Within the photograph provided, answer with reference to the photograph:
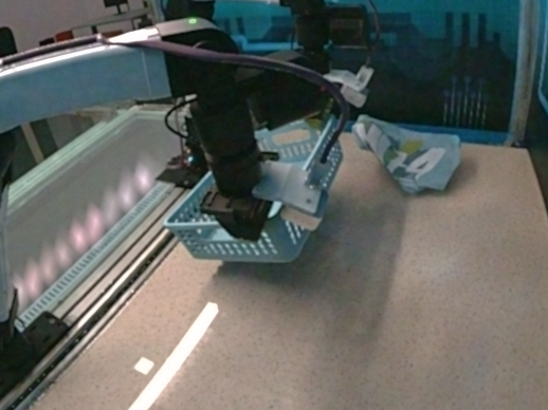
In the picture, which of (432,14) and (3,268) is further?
(432,14)

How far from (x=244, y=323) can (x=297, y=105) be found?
1.139 feet

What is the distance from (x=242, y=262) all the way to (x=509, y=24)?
812 mm

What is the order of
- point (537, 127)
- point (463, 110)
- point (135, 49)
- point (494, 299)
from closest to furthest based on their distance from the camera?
point (135, 49) < point (494, 299) < point (537, 127) < point (463, 110)

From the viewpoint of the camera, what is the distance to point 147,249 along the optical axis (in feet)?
2.296

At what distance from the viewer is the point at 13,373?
1.494 ft

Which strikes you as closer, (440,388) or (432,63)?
(440,388)

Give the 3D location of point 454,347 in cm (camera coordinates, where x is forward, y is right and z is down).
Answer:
(48.5, 26.4, 20.7)

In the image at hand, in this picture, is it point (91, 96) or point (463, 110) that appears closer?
point (91, 96)

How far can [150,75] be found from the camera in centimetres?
28.5

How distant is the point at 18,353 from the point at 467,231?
2.532 feet

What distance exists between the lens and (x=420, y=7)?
792 millimetres

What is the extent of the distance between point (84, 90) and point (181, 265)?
0.436 meters

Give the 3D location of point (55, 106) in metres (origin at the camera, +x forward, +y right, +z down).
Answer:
(0.277, -0.185, -0.082)

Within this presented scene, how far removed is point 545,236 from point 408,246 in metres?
0.284

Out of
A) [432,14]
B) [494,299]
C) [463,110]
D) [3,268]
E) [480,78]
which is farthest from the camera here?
[463,110]

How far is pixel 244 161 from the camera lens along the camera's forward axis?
37.7 cm

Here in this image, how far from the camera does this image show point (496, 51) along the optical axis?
784 millimetres

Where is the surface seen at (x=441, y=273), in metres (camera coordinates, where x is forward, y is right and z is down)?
(0.592, 0.281, 0.119)

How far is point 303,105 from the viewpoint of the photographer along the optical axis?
14.16 inches

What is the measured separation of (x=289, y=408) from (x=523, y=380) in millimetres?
323

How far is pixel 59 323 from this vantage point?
546 millimetres

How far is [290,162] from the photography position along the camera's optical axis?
755 millimetres
